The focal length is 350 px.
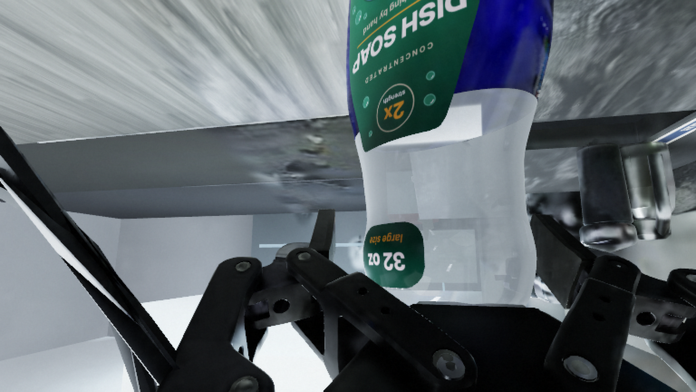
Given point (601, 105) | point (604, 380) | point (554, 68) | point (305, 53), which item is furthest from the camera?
point (305, 53)

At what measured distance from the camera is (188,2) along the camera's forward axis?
4.918 ft

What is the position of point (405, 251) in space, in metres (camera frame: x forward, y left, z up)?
(0.131, -0.021, -0.021)

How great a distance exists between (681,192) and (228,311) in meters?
1.064

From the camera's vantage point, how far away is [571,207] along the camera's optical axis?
1065 millimetres

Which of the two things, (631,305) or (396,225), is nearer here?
(631,305)

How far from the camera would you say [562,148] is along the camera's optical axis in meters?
0.673

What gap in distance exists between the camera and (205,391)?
0.226 feet

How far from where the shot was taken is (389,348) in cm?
7.8

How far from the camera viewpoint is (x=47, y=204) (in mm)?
68

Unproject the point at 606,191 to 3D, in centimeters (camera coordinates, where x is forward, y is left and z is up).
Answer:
(62.2, -45.7, 0.7)

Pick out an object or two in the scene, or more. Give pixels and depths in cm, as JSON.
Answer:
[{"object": "black cylinder", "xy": [596, 167], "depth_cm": 63.7}]

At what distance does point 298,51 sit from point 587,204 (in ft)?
5.222

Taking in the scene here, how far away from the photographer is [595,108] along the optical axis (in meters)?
0.499

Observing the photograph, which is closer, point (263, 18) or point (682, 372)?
point (682, 372)

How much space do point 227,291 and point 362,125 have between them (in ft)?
0.332

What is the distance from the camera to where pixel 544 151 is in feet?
2.260

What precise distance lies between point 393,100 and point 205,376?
0.397 feet
